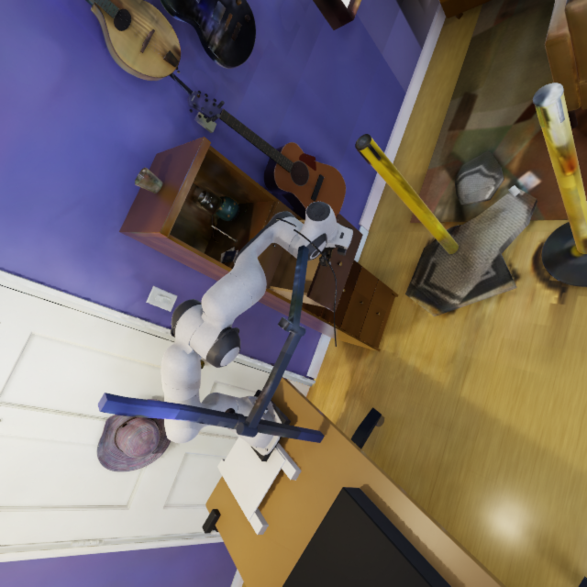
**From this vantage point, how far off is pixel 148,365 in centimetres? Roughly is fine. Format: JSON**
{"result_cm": 171}

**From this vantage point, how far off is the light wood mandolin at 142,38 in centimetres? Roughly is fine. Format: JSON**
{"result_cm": 139}

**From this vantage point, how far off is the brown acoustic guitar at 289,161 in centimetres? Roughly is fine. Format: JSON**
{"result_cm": 191}

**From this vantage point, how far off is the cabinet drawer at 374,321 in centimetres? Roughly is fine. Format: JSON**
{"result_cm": 212}

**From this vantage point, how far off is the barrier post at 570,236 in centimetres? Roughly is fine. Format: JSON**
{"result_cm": 173}

